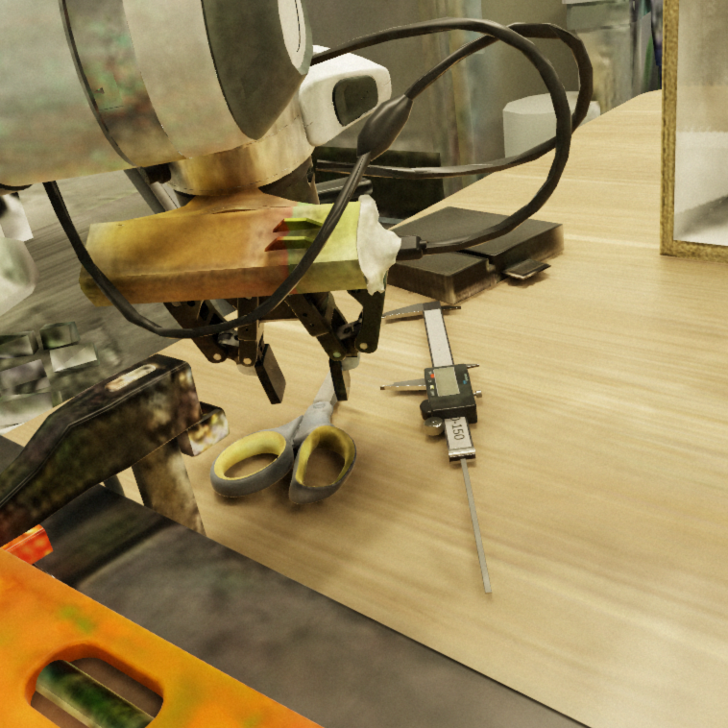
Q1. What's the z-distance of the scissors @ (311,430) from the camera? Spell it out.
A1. five hundred forty-three millimetres

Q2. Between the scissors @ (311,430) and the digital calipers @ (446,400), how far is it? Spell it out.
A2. ninety millimetres

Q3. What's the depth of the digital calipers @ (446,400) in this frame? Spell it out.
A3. five hundred fifty-four millimetres

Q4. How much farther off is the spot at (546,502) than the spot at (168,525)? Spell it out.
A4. one hundred eighty-eight millimetres

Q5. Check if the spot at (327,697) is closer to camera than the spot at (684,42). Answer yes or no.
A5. yes

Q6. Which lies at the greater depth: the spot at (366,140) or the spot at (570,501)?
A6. the spot at (570,501)

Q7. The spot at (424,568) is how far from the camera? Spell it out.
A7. four hundred thirty-six millimetres

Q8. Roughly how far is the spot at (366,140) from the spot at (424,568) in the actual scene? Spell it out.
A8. two hundred fifteen millimetres

